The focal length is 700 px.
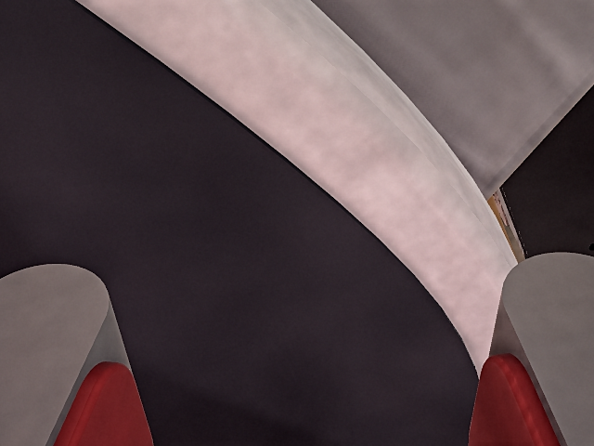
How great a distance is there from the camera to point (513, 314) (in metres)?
0.088

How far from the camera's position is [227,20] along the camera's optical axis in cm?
14.3

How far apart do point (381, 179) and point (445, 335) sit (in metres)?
0.056

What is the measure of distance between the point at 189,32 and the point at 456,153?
4.17 inches

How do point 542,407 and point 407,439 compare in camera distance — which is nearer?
point 542,407

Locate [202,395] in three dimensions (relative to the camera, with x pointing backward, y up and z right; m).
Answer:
(-0.207, -0.051, -0.028)

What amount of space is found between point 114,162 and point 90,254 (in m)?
0.028

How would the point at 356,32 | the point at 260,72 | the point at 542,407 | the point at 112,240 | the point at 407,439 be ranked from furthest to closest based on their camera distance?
the point at 407,439 → the point at 356,32 → the point at 112,240 → the point at 260,72 → the point at 542,407

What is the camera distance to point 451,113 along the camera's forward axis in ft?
0.696

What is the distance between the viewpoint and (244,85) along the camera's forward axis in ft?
0.499

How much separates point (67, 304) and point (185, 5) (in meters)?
0.073

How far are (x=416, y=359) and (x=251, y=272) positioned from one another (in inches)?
2.25

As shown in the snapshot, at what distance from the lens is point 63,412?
0.080 m

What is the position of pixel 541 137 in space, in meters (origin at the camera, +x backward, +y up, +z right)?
(-0.220, 0.027, 0.077)

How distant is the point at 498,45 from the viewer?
200mm

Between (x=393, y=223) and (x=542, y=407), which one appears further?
(x=393, y=223)

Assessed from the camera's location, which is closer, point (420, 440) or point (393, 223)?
point (393, 223)

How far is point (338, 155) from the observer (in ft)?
0.535

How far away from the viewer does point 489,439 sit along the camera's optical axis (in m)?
0.092

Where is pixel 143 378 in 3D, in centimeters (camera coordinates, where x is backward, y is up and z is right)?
(-20.2, -4.5, -4.4)

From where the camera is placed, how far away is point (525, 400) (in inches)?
3.12

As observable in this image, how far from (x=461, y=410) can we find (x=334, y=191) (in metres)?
0.090

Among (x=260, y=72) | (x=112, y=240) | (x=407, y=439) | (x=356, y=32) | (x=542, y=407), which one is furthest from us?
(x=407, y=439)
